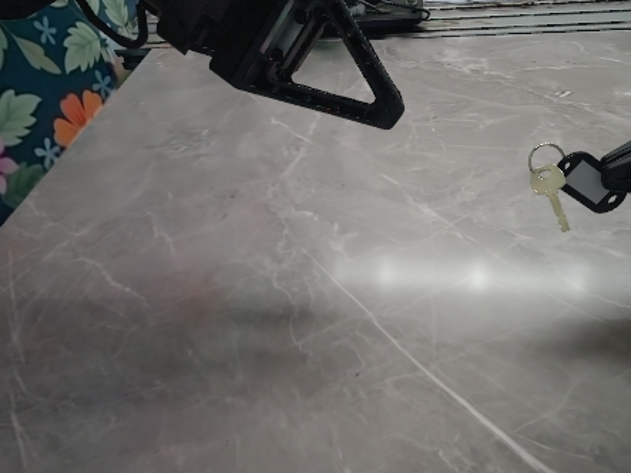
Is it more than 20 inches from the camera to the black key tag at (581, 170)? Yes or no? no
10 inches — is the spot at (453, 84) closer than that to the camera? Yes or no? no
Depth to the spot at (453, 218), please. 11.8 inches
